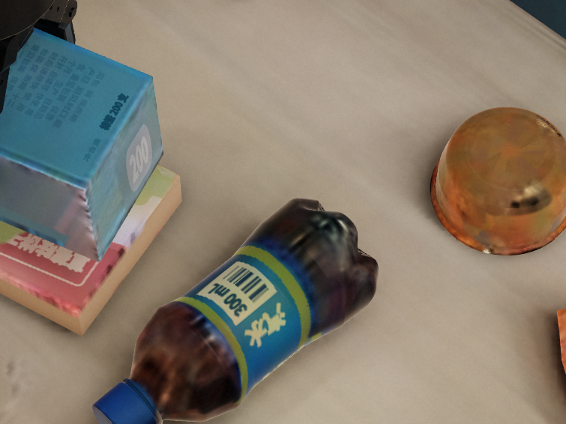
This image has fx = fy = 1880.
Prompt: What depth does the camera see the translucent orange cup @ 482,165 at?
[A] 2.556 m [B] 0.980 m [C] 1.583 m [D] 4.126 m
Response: B

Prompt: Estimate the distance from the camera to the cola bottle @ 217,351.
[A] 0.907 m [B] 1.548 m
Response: A

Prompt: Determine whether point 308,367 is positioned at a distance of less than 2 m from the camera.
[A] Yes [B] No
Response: A

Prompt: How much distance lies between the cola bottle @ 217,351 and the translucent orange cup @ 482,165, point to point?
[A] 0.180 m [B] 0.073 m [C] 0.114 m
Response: A

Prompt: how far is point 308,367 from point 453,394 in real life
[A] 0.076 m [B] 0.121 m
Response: A

